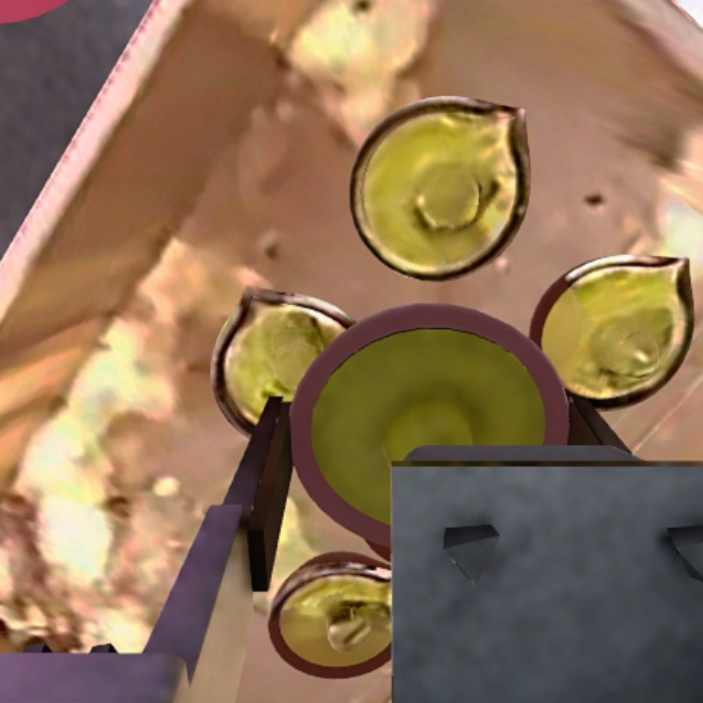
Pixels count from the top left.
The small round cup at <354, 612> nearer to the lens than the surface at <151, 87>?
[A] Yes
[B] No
[B] No
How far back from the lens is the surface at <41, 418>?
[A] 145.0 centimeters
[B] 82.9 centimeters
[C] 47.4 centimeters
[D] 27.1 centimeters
[D] 27.1 centimeters
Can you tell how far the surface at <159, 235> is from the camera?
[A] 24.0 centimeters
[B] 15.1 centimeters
[A] 24.0 centimeters
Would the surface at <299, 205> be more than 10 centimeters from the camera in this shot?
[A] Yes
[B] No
[A] Yes
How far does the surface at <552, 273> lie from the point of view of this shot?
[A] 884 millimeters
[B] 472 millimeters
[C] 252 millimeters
[C] 252 millimeters
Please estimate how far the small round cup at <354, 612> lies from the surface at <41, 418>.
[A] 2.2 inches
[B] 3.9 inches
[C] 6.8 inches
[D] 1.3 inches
[C] 6.8 inches
